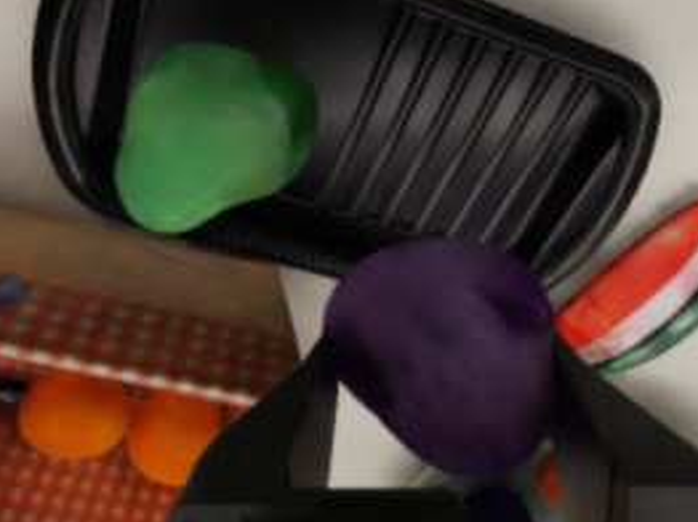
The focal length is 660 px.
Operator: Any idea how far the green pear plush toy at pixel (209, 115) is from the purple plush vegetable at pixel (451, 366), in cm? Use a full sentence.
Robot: A string stretched from the green pear plush toy at pixel (209, 115) to the purple plush vegetable at pixel (451, 366) would measure 12.3 centimeters.
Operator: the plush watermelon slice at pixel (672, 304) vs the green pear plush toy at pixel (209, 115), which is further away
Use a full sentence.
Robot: Comparing the green pear plush toy at pixel (209, 115) and the plush watermelon slice at pixel (672, 304), the more distant object is the plush watermelon slice.
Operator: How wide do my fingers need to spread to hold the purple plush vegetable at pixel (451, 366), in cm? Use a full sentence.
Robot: The width across the purple plush vegetable at pixel (451, 366) works out to 7.2 centimeters.
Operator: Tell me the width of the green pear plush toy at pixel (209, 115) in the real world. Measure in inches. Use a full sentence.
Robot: The green pear plush toy at pixel (209, 115) measures 2.6 inches across.
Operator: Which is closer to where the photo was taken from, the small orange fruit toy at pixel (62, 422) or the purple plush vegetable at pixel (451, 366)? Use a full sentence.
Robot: Of the small orange fruit toy at pixel (62, 422) and the purple plush vegetable at pixel (451, 366), the lower depth value goes to the purple plush vegetable.
